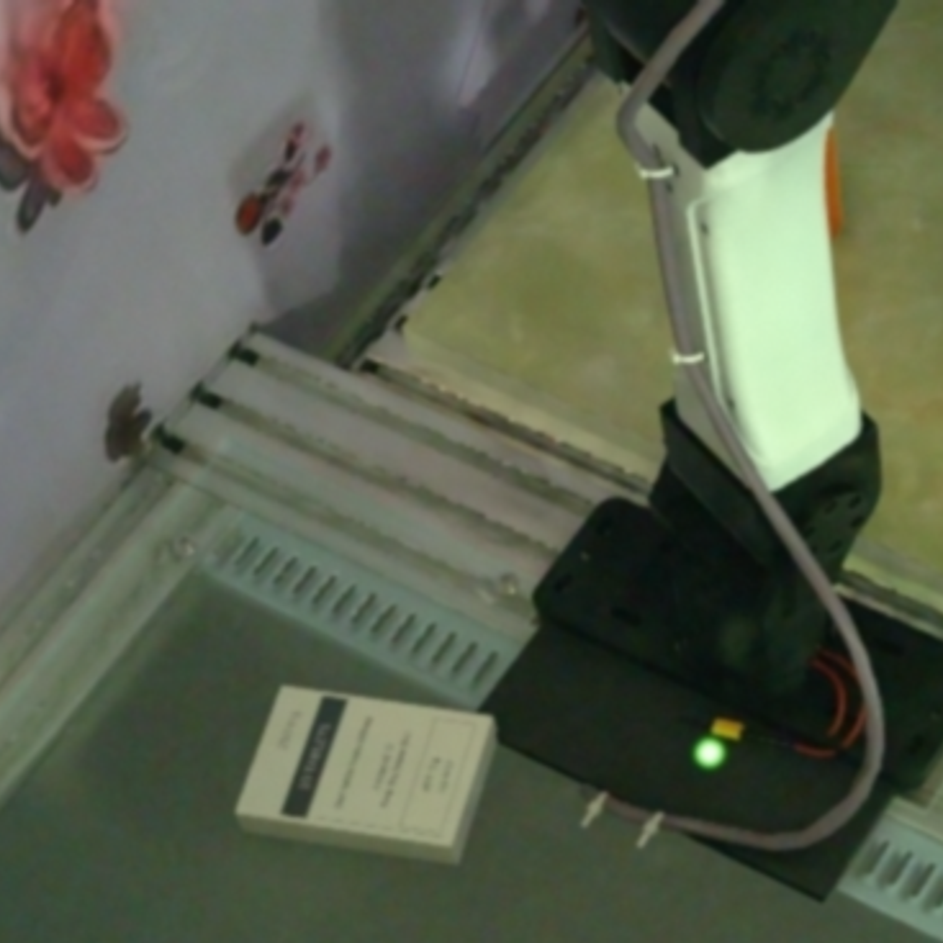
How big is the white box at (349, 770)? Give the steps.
Physical size: about 10.0 cm
Edge pixels: (254, 755), (480, 791)
Size in pixels = sqrt((480 - 254)^2 + (791 - 755)^2) = 229 px
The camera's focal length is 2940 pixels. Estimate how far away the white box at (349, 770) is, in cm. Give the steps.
Depth = focal length * physical size / size in pixels = 2940 * 10.0 / 229 = 128.4 cm
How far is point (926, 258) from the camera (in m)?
1.424
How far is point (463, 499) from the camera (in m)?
1.364
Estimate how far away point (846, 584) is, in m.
1.351
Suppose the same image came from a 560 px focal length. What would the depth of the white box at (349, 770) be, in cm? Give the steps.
Depth = focal length * physical size / size in pixels = 560 * 10.0 / 229 = 24.5 cm
